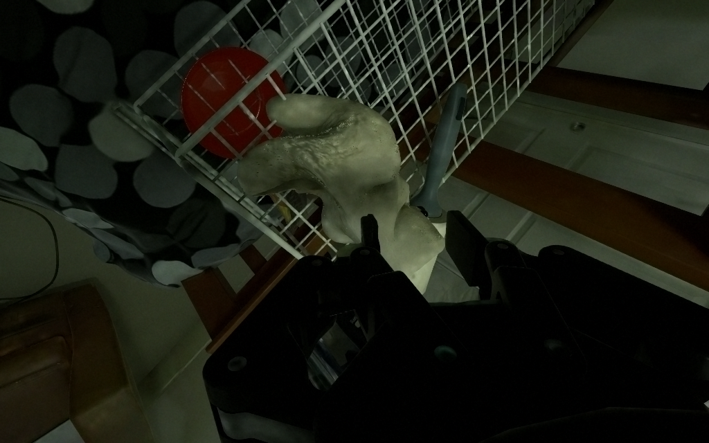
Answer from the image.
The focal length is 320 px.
Which way is the white wire shelf rack at column 217, row 27, left or right of the gripper jaws? left
find the forward offset of the white wire shelf rack at column 217, row 27 from the fingertips along the gripper's axis approx. 258 millimeters
To get the tool pointing straight at the wire shelf at column 331, row 9, which way do I go and by how much? left 40 millimeters; up 120 millimeters
Which way should the end effector shift to line up with point column 595, row 202, left or right? right
